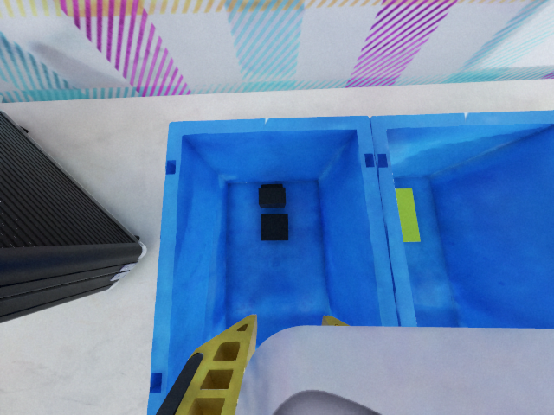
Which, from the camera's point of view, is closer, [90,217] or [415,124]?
[415,124]

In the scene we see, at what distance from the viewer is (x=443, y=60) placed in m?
0.263

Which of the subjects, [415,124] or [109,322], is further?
[109,322]

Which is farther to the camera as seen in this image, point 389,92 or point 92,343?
point 389,92

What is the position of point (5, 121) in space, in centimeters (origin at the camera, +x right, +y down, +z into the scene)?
(-34.5, -11.0, 21.9)

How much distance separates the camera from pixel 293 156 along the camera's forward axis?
0.551ft

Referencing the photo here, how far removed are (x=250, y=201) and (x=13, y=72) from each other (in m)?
0.387

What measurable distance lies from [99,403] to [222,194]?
27.2cm

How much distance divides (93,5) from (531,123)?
419 millimetres

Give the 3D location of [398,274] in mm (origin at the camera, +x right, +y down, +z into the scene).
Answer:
(79, 43, 111)

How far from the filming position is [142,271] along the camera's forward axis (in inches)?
8.56

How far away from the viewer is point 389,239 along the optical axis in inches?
4.53

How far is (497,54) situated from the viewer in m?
0.257

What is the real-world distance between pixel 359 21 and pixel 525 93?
0.291m

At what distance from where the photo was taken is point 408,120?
0.426 ft

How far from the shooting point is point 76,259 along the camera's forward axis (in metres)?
0.134

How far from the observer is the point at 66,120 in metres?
0.252
